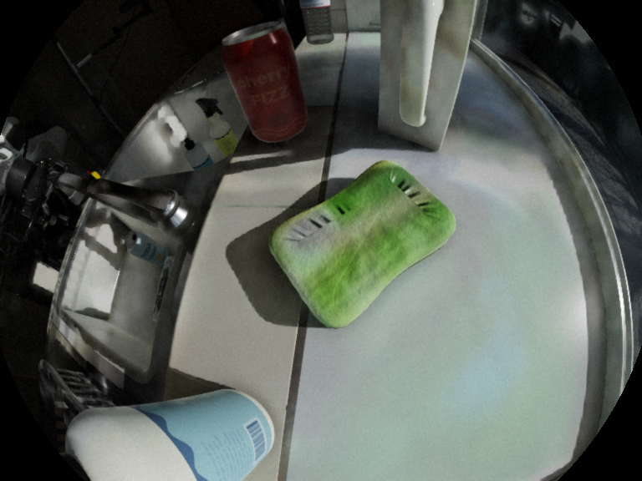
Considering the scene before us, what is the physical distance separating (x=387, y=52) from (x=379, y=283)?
0.180 meters

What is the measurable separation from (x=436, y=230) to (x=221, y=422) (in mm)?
168

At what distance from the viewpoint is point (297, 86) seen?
18.5 centimetres

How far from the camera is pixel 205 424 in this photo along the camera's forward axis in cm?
7.0

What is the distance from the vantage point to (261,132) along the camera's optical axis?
21.5cm

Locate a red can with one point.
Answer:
[255, 58]

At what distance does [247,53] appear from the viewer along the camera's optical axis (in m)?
0.135

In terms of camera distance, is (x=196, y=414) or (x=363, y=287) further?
(x=363, y=287)

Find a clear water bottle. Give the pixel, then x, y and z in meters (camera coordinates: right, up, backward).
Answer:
(316, 14), at (-0.009, 0.457, -0.312)

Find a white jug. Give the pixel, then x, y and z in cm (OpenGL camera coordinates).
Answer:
(427,103), at (9.3, 12.0, -16.3)

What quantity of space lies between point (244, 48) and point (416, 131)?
0.173m

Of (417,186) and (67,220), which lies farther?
(67,220)

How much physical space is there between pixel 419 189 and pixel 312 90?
228 millimetres

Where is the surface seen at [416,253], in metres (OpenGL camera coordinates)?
(0.060, -0.008, -0.138)

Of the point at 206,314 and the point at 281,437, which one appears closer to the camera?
the point at 281,437

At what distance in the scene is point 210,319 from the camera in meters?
0.160

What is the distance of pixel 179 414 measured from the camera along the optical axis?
0.066 meters

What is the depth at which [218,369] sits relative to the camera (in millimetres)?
142

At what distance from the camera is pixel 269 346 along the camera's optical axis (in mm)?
147

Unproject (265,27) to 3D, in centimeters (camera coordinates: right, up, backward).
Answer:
(-5.1, 19.4, -14.5)
